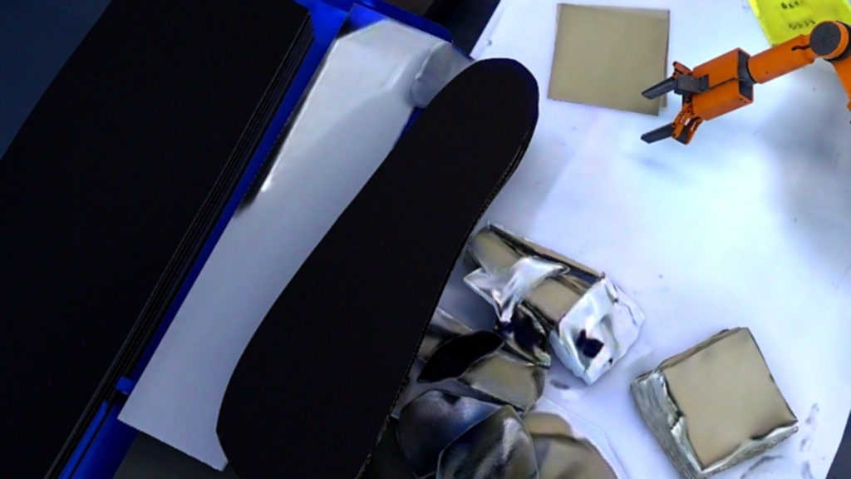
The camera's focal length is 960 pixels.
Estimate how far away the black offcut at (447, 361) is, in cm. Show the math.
Actual span ≈ 13.7 cm
Endpoints: (418, 383), (491, 331)
Apparent span = √((491 − 418)² + (383 − 331)²) = 90 px
Distance from the camera = focal length × actual span ÷ apparent span = 960 × 13.7 ÷ 90 = 146.1 cm
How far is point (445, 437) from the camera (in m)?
1.482
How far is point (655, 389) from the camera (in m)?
1.431
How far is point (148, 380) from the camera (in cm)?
149.1
